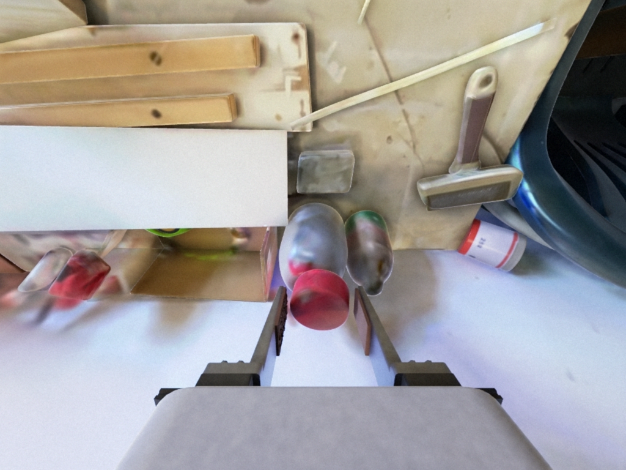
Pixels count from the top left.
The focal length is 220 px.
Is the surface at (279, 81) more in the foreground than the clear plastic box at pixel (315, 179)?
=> yes
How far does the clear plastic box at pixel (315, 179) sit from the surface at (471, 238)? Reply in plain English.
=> Close to 225 mm.
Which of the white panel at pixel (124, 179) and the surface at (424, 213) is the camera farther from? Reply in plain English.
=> I'd go with the surface at (424, 213).
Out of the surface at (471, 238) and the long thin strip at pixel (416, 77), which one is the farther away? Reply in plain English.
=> That would be the surface at (471, 238).
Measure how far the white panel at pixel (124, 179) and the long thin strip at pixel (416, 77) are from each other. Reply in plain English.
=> The distance is about 285 mm.
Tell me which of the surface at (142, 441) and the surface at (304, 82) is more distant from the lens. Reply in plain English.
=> That's the surface at (304, 82).
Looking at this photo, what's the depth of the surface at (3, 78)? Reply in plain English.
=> It's about 177 mm away.
